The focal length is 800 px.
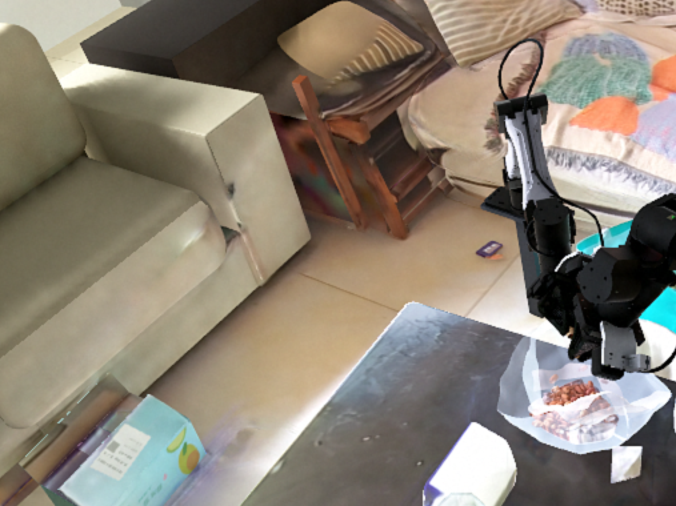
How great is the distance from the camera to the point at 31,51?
2267mm

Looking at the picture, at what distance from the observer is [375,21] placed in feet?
8.120

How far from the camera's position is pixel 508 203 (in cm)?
189.4

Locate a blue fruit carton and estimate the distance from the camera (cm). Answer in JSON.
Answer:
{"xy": [166, 444], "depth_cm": 187.5}

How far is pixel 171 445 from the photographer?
6.199 ft

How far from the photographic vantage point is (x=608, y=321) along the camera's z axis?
1.144 meters

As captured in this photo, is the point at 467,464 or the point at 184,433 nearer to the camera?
the point at 467,464

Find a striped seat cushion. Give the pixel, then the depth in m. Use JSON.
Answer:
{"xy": [323, 35], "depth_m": 2.505}

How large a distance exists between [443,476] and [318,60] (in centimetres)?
156.0

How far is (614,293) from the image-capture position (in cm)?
105.2

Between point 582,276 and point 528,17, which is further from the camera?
point 528,17

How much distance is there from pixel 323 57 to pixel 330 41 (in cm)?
6.3

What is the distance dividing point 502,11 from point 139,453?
1.569m

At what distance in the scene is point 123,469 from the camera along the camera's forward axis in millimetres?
1820

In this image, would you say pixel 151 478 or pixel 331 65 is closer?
pixel 151 478

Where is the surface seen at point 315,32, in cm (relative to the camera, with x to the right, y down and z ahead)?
(-7.1, -69.5, 253.7)

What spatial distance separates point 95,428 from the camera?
6.486 ft

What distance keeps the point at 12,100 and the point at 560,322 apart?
1694 millimetres

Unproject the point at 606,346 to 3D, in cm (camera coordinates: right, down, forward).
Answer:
(37.3, 13.1, 111.2)
